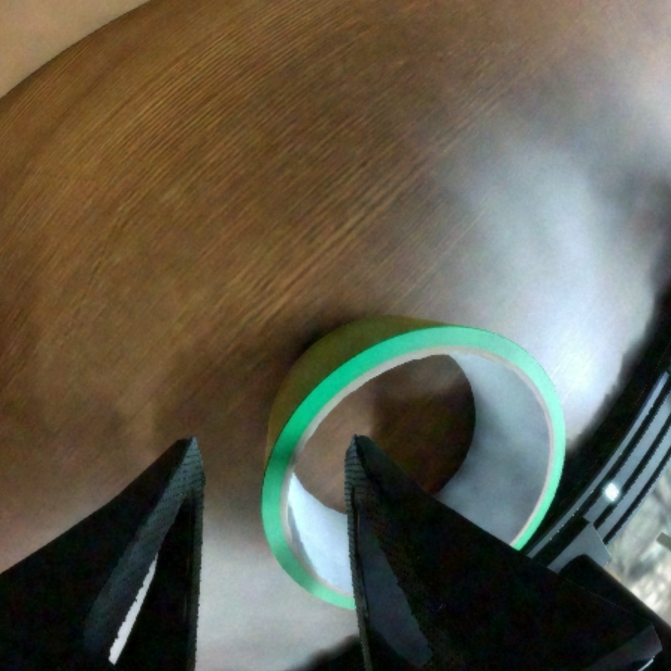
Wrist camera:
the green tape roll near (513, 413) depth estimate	115 mm
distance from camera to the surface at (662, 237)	156 mm
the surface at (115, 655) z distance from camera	139 mm
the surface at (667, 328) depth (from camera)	153 mm
